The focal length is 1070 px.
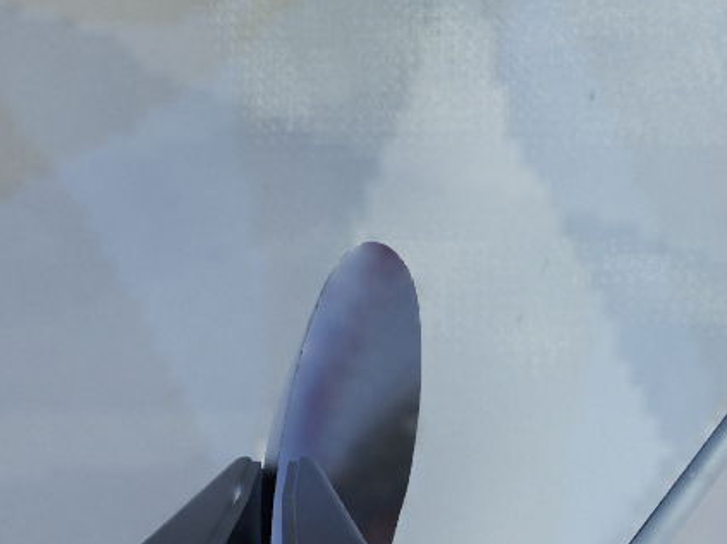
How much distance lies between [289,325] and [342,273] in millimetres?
99

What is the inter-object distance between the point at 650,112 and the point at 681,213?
0.03 metres

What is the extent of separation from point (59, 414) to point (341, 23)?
8.8cm

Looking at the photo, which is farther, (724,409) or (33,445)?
(724,409)

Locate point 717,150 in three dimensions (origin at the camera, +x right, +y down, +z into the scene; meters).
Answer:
(0.097, -0.034, 0.298)

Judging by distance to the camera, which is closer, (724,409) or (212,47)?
(212,47)

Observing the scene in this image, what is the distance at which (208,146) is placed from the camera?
18.6cm

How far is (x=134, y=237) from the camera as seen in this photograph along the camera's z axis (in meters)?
0.18

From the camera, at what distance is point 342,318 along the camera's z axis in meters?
0.12

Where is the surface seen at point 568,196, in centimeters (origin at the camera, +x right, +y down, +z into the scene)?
(4.9, -1.8, 25.8)

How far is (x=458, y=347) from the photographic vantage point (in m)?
0.24

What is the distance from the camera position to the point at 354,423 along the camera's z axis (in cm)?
13.7

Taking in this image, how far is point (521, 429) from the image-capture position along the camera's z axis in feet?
0.85

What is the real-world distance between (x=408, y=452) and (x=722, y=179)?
192 millimetres

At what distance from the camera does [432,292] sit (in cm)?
23.1

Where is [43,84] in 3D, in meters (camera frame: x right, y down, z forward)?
(-0.049, -0.029, 0.163)

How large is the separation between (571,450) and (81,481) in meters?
0.14

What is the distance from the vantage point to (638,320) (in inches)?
11.27

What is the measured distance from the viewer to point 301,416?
126 millimetres

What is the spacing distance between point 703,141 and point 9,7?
7.82 inches
